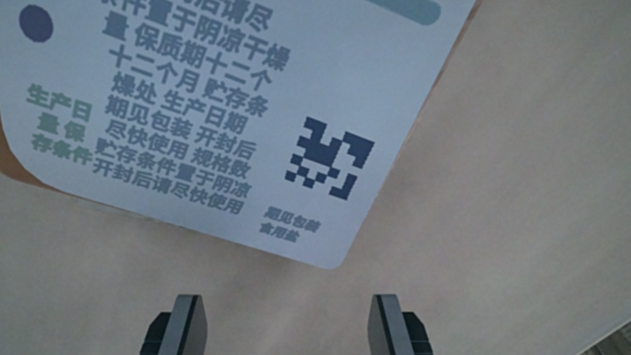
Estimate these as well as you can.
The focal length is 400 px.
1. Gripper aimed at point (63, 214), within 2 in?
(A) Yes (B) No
(B)
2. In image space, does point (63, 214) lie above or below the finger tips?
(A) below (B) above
(B)
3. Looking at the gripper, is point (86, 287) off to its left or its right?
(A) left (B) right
(A)
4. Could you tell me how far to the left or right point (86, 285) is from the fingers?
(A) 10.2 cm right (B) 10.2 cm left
(B)
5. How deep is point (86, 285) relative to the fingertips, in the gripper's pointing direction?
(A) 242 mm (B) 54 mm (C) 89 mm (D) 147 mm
(B)
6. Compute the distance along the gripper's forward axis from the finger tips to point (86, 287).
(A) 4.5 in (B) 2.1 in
(B)
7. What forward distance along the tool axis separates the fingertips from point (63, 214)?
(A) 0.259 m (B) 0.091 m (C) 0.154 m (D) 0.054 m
(D)
